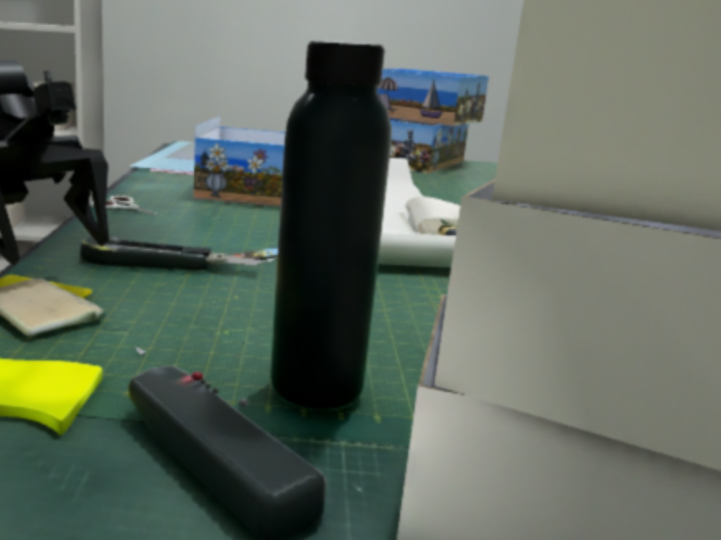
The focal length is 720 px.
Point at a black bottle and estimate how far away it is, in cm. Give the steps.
Position in the image: (313, 209)
Edges: (317, 409), (342, 84)
Span in the image = sqrt((342 - 317)^2 + (409 - 84)^2) = 326 px
True span: about 21.8 cm
Depth = focal length * true span / span in the image = 720 * 21.8 / 326 = 48.1 cm
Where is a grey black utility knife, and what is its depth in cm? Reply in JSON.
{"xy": [112, 251], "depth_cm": 76.8}
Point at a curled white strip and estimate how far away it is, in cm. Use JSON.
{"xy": [435, 208], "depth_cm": 98.6}
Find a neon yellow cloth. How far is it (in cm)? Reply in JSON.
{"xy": [73, 384], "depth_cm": 50.3}
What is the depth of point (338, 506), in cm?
40.3
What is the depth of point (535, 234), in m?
0.30
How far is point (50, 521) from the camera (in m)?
0.38
